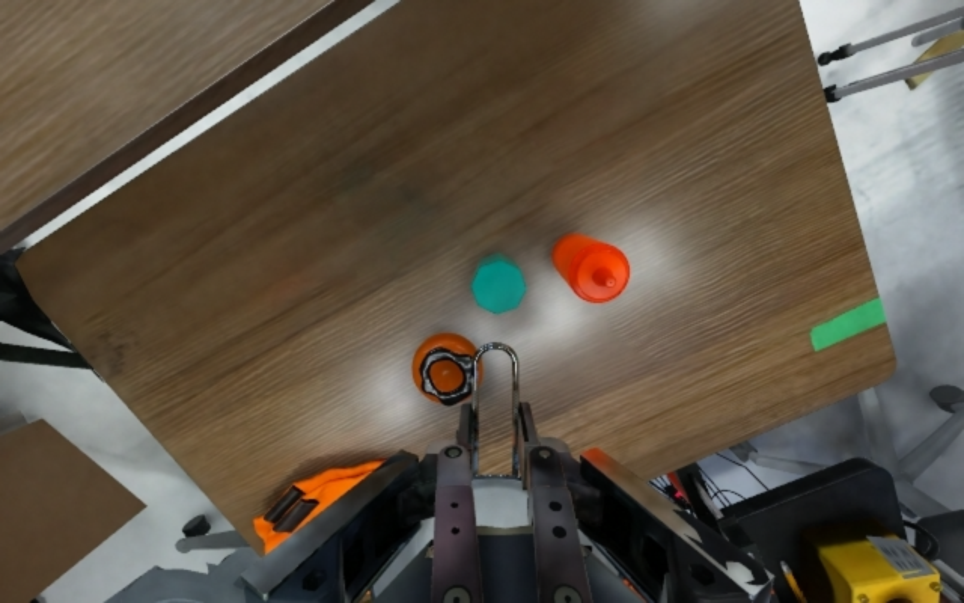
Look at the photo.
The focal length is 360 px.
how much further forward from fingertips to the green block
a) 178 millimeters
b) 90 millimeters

b

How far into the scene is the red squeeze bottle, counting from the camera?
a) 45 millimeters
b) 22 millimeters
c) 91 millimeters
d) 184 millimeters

d

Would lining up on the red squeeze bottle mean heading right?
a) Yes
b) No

a

